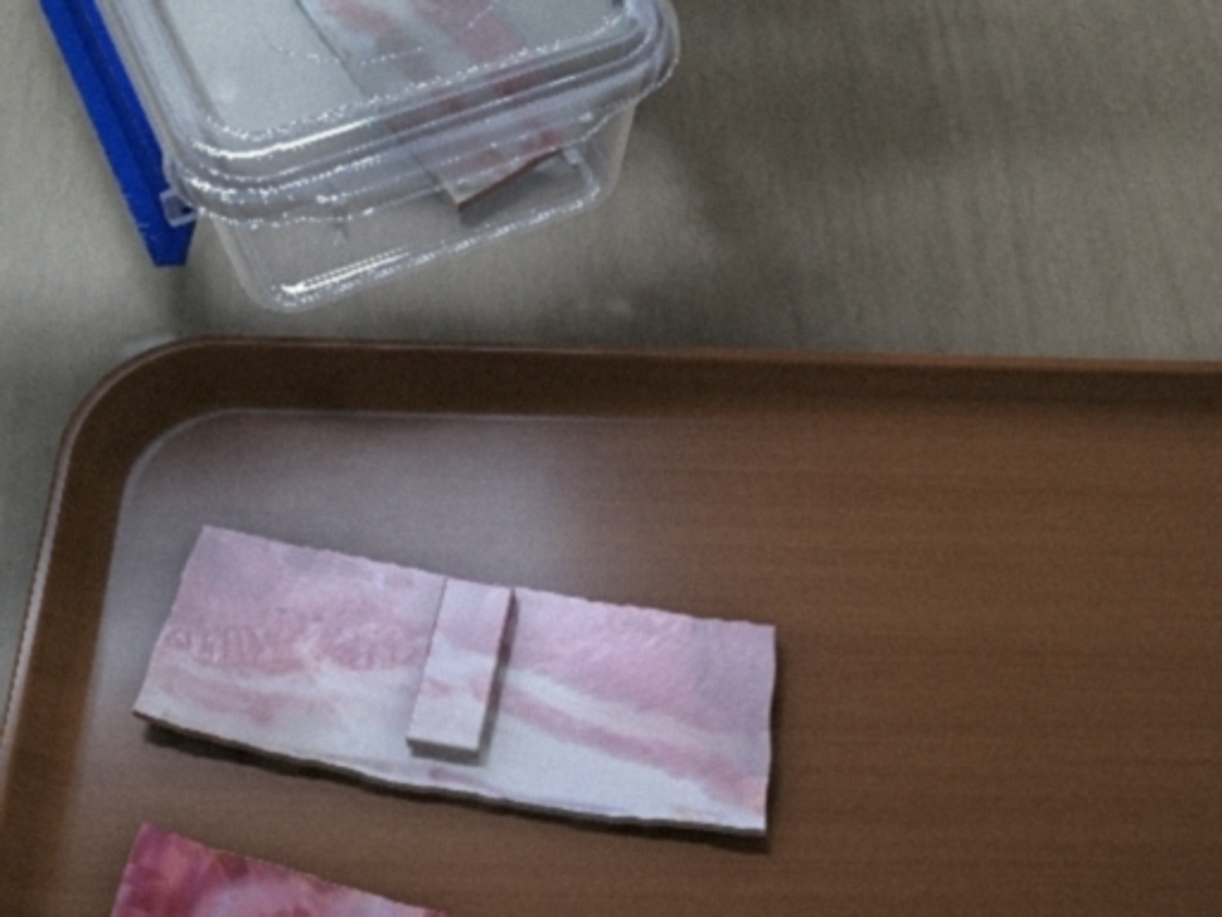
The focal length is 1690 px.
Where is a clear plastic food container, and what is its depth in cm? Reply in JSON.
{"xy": [375, 225], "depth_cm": 45.8}
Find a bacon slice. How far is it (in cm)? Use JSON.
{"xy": [492, 650], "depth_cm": 41.7}
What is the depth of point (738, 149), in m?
0.523
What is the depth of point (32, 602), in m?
0.418
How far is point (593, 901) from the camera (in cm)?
39.6
